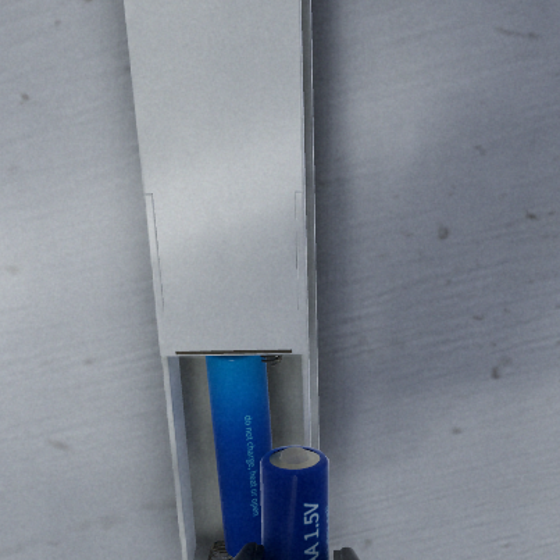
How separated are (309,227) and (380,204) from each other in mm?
18

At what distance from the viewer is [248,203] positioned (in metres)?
0.136

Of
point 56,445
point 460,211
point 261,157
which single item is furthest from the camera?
point 56,445

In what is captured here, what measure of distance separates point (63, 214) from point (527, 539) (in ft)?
0.376

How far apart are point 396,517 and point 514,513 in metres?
0.025

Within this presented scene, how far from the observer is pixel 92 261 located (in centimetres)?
16.3

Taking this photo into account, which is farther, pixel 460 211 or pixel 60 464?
pixel 60 464

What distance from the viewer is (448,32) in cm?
14.4

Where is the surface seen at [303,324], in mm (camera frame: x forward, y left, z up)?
(144, -4, -7)

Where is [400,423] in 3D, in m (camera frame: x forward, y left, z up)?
(0.174, -0.024, -0.028)

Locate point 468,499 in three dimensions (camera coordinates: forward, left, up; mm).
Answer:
(181, -39, -45)

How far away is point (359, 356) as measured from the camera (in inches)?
6.63

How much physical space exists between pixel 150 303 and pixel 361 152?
0.048m

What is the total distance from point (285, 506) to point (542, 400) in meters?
0.066

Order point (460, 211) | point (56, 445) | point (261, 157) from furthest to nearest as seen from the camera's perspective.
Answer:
point (56, 445) → point (460, 211) → point (261, 157)

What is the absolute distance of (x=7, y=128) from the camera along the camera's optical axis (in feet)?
0.505

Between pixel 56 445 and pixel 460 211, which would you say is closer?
pixel 460 211

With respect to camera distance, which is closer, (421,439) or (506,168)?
(506,168)

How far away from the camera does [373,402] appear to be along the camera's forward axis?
0.172 meters

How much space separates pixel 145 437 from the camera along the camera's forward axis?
17.7 centimetres

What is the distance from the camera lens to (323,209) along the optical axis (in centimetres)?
15.7

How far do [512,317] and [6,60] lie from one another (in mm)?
98

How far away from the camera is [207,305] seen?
0.470 ft
